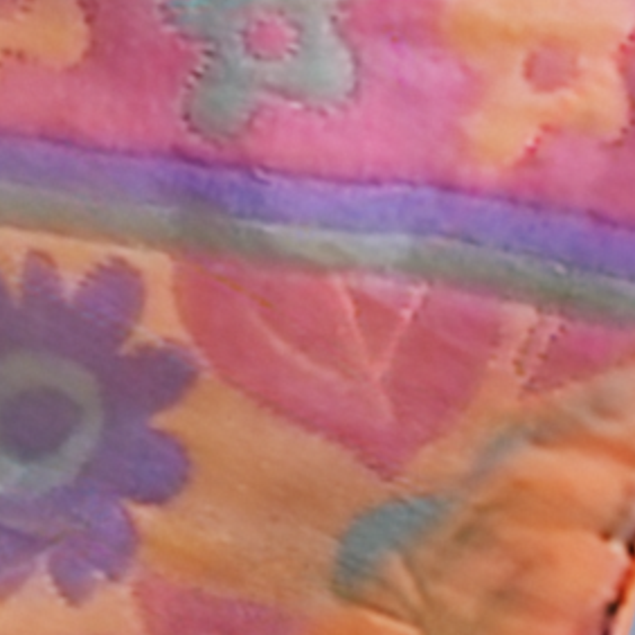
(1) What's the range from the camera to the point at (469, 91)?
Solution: The camera is 24.3 centimetres from the point at (469, 91).
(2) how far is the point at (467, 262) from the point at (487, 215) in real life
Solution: Straight line: 0.8 centimetres.
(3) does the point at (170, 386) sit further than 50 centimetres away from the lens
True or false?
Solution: false
